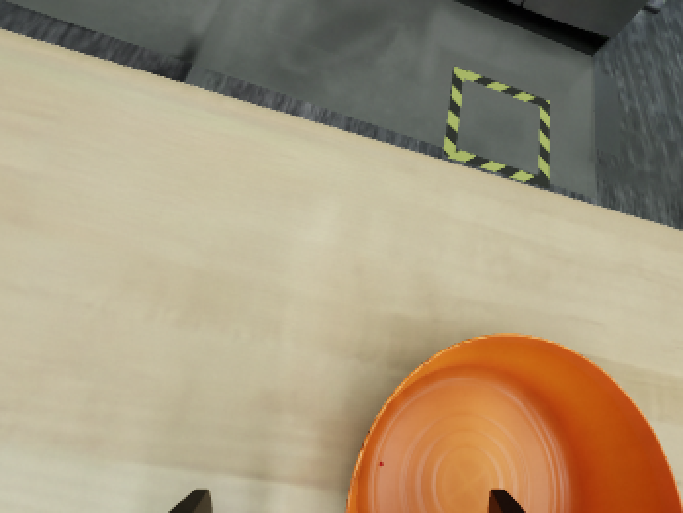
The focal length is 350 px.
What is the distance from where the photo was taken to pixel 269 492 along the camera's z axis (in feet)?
0.447

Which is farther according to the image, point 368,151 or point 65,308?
point 368,151

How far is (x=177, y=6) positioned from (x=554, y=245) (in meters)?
1.763

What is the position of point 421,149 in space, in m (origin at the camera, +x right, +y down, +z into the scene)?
(0.341, -0.421, 1.411)

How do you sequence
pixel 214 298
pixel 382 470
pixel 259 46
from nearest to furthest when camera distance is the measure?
pixel 382 470 → pixel 214 298 → pixel 259 46

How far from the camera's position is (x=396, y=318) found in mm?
165

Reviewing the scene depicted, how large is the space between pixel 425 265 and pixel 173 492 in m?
0.142

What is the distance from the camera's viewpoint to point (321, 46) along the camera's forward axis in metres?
1.526

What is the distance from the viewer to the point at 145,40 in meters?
1.414

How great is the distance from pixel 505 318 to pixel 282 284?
11.3 centimetres

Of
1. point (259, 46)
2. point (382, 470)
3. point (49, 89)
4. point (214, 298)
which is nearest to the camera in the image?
point (382, 470)

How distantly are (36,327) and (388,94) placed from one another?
5.052 feet

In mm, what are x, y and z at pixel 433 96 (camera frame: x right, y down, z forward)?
(415, -677, 1517)

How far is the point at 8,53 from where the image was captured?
0.623ft

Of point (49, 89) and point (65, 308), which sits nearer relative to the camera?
point (65, 308)

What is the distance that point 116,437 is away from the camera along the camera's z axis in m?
0.139

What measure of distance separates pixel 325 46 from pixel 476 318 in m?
1.631

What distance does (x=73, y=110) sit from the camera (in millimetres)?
183

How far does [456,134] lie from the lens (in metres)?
1.464

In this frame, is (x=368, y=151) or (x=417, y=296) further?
(x=368, y=151)

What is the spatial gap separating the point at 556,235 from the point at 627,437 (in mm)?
109

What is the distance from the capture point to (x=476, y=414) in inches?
5.93

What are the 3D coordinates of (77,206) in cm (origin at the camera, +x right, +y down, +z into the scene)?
(-11.2, -2.0, 16.8)
